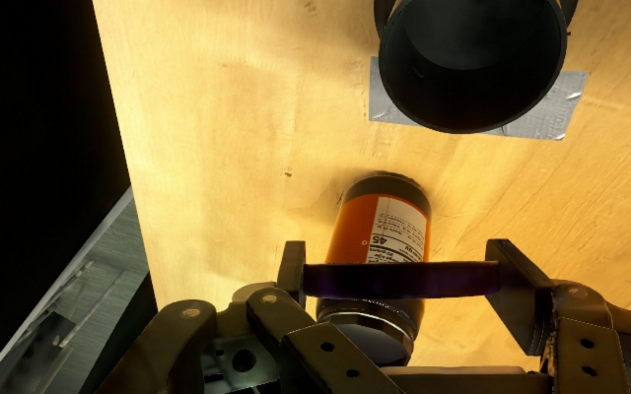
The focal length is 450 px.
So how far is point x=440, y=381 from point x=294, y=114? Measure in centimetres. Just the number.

25.9

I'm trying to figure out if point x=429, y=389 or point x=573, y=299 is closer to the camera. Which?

point x=429, y=389

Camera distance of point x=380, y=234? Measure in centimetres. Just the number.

29.3

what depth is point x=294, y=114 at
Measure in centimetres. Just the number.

32.4

